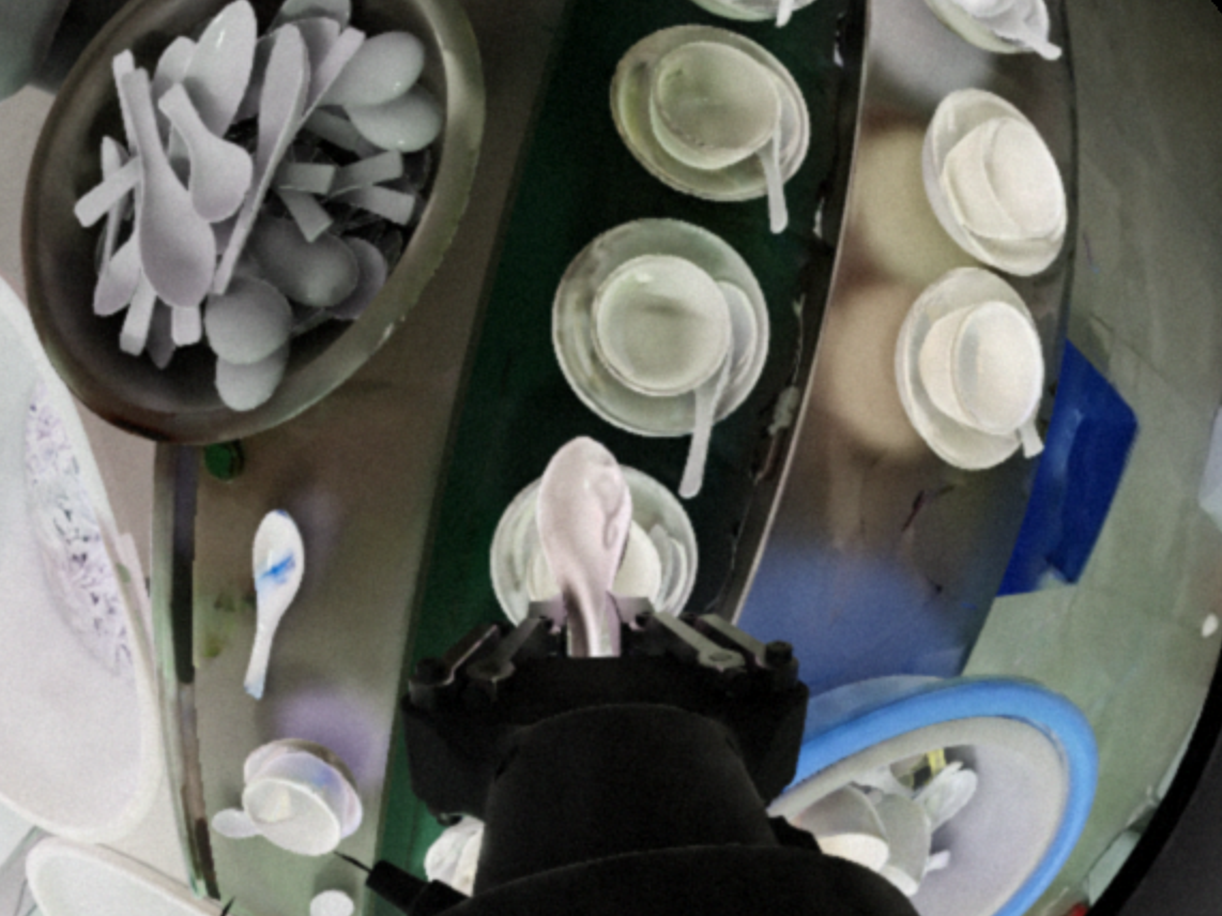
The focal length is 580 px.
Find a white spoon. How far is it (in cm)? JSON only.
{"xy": [600, 489], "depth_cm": 22.2}
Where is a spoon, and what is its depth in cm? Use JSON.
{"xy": [176, 272], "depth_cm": 20.4}
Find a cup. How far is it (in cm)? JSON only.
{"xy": [673, 337], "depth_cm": 31.7}
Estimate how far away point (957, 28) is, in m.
0.211
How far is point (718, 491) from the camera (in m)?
0.351
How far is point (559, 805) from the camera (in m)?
0.069
